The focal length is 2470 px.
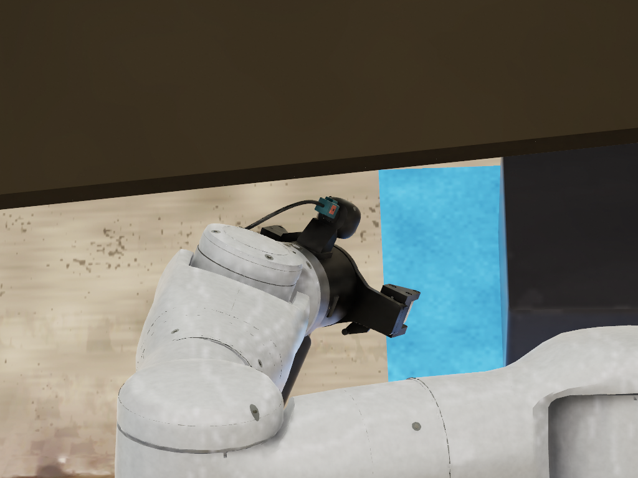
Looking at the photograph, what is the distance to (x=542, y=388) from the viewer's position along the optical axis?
1.54 m

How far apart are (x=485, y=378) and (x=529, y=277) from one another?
559 millimetres

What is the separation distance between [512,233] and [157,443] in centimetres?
72.6

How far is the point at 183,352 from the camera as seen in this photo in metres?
1.58

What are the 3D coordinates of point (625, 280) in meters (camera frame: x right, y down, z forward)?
(0.259, 0.035, 2.087)

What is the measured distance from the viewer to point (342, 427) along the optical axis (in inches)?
58.48

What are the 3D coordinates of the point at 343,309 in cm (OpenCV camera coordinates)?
(1.9, 5.5, 192.5)

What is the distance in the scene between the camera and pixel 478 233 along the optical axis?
7.522 feet

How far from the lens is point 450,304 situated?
2244mm

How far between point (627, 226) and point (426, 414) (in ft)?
2.17

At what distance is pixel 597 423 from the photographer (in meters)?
1.54

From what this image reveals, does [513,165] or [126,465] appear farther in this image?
[513,165]

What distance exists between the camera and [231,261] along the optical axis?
1.76 metres

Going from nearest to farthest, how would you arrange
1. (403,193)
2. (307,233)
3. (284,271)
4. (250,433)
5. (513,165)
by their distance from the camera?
(250,433), (284,271), (307,233), (513,165), (403,193)

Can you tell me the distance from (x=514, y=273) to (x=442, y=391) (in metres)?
0.58

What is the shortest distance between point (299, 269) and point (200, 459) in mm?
355

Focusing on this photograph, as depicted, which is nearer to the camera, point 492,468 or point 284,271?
point 492,468

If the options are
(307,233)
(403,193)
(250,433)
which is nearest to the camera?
(250,433)

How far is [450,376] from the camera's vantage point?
1545mm

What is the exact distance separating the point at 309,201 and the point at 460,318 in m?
0.41

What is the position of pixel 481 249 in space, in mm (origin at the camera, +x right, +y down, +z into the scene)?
(150, 10, 2281)

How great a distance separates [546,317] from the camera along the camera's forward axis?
2.08m

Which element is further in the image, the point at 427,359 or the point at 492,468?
the point at 427,359
